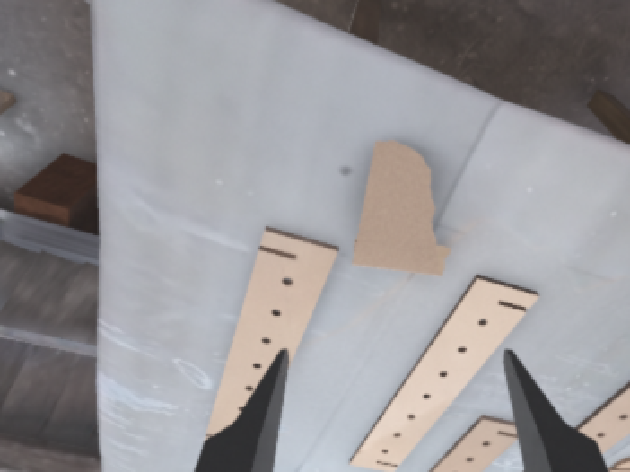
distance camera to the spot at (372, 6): 679 millimetres
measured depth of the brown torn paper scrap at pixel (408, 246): 172 millimetres
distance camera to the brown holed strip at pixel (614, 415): 263 millimetres
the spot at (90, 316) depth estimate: 940 millimetres
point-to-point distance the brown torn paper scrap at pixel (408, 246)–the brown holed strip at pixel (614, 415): 210 millimetres
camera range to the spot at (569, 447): 96 millimetres
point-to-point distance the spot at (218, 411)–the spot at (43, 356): 718 millimetres
